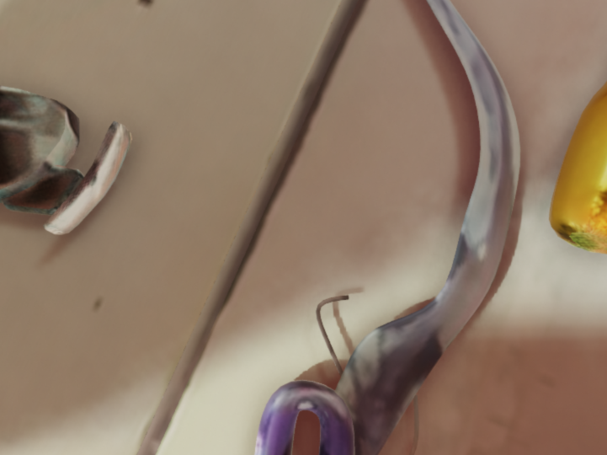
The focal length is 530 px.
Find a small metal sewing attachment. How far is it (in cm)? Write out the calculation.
Pixel: (7, 144)
Edges: (2, 202), (39, 95)
Size in pixels = √((39 − 2)² + (202 − 95)²) = 113 px
Real size ≈ 2.7 cm
Distance from the camera = focal length × real size / size in pixels = 530 × 2.7 / 113 = 12.7 cm
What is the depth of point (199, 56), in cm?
13.5
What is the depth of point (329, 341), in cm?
12.2
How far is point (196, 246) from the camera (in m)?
0.129
